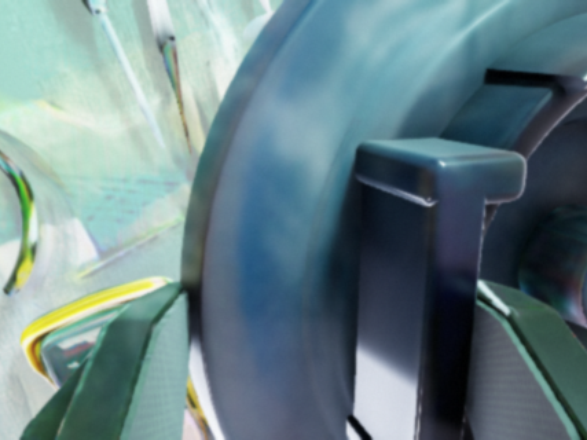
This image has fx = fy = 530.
Pixel (x=424, y=248) sits 8.2 cm from the camera.
The picture puts pixel (x=586, y=182) at a depth of 12.8 cm.
Measured from the camera, pixel (x=61, y=380) is 24.7 cm away.
From the viewpoint of this photo, pixel (x=546, y=201) is 12.5 cm away.
In this image, the depth of pixel (x=572, y=370) is roughly 6.7 cm.
